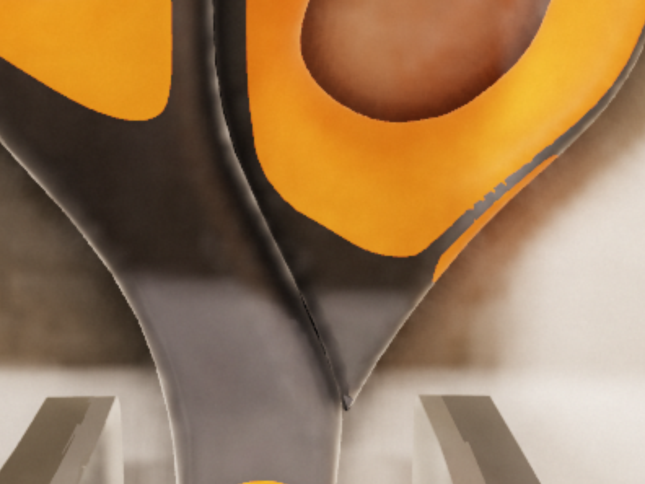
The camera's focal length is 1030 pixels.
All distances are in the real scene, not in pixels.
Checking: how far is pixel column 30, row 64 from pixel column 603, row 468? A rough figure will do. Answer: 8 centimeters
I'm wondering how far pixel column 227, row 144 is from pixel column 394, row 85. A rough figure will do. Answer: 2 centimeters
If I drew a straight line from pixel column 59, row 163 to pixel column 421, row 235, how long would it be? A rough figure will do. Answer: 3 centimeters
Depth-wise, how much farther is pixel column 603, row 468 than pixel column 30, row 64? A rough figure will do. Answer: 4 centimeters
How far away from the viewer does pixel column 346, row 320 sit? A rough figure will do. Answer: 10 centimeters
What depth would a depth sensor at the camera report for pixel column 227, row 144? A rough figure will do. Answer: 9 centimeters
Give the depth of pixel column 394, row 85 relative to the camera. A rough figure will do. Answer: 10 centimeters
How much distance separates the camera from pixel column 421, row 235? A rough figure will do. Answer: 10 centimeters
